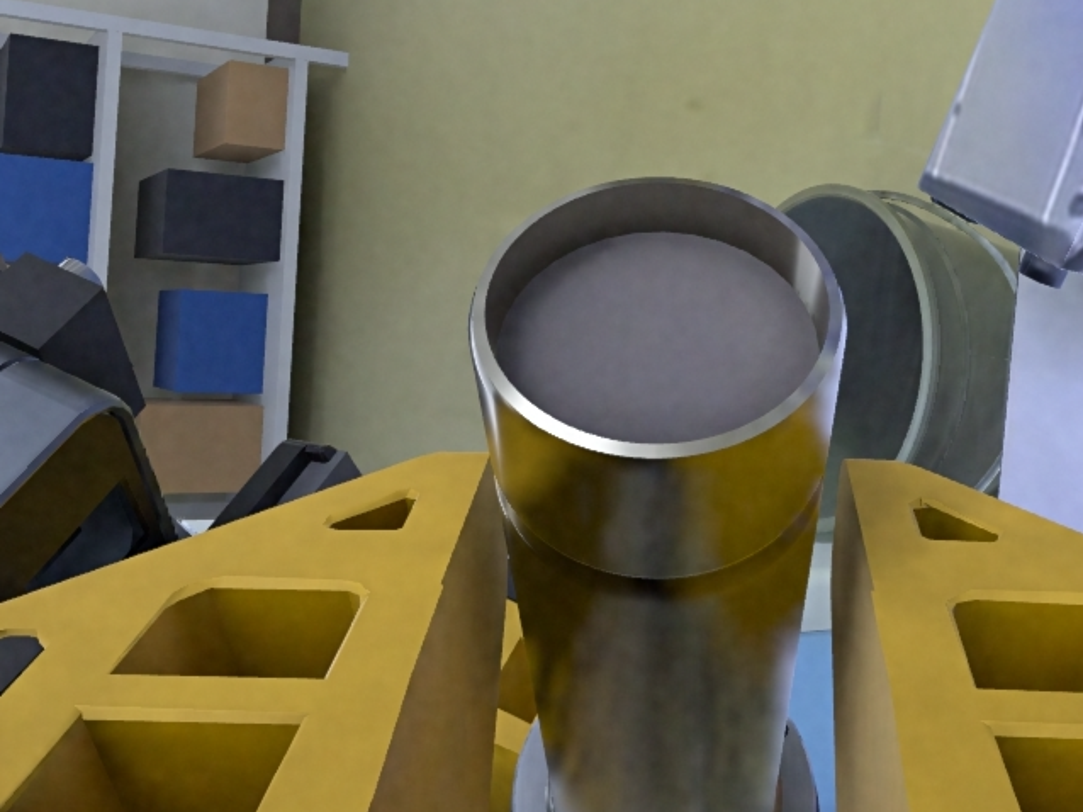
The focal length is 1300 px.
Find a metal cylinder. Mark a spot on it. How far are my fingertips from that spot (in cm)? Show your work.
Where the fingertips would meet: pixel (668, 494), depth ≈ 9.7 cm
Metal cylinder: pixel (640, 338), depth ≈ 7.5 cm
Forward = object depth - fingertip depth = 7.5 - 9.7 = -2.2 cm
Right of the fingertips ≈ -0.2 cm
Down from the fingertips ≈ -1.2 cm
Total distance = √(forward² + right² + down²) = √((-2.2)² + (-0.2)² + (-1.2)²) = 2.5 cm
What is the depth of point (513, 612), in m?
0.191
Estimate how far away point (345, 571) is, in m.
0.075
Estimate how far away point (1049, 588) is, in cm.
7.3
